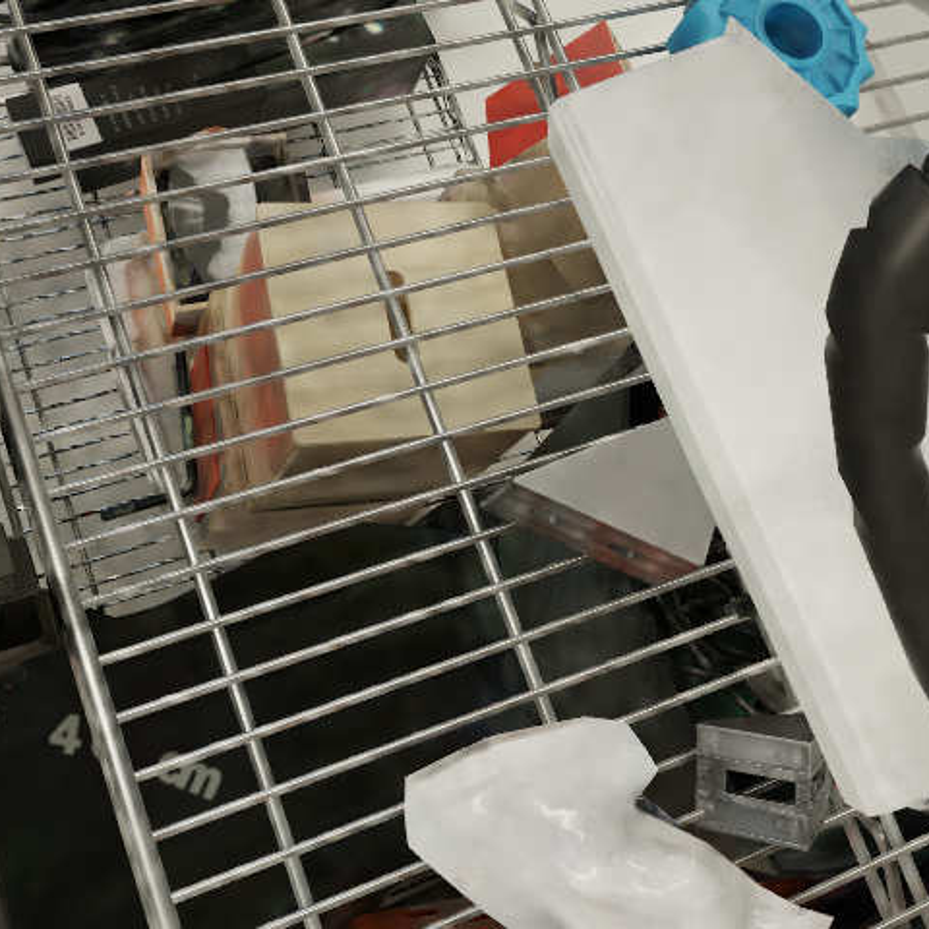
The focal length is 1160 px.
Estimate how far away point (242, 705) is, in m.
0.395
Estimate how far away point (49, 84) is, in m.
0.961
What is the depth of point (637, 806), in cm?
37.8
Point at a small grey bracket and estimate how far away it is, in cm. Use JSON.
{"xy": [798, 825], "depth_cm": 39.9}
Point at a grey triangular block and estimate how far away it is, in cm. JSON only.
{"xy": [647, 488], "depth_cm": 40.6}
